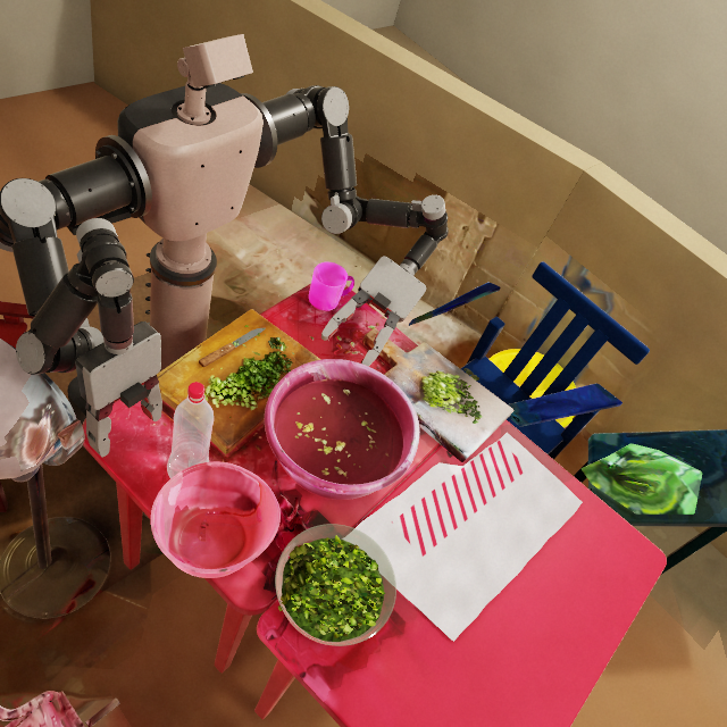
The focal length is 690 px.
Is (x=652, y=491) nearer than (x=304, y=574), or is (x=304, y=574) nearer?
(x=304, y=574)

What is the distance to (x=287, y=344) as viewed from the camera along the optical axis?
1.765 m

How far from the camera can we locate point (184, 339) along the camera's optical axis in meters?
1.885

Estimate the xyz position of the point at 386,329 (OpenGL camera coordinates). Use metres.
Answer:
(0.059, 0.084, -1.744)

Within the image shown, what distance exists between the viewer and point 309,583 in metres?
1.378

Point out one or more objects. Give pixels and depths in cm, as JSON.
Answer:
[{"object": "light brown wooden cutting board", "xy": [187, 372], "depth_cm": 164.0}, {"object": "blue chair", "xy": [543, 409], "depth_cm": 209.1}, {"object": "white sheet", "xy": [475, 544], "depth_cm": 157.2}, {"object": "pink plastic bowl", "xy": [216, 535], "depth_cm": 143.5}, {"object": "green packet", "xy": [678, 489], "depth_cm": 211.4}]

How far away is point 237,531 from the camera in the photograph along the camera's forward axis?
1.453 metres

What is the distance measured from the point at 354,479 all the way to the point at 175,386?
46.9 centimetres

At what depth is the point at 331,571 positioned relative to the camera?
1401 millimetres

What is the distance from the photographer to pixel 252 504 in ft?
4.787

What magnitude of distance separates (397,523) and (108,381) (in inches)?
28.11

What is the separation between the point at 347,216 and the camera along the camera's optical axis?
1746 millimetres

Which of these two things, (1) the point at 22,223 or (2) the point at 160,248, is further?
(2) the point at 160,248

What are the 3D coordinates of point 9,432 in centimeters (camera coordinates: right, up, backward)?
(-62.8, -12.2, -122.9)

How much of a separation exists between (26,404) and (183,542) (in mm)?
410

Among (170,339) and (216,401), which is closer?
(216,401)

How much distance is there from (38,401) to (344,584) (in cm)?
68.3

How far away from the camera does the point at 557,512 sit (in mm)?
1684
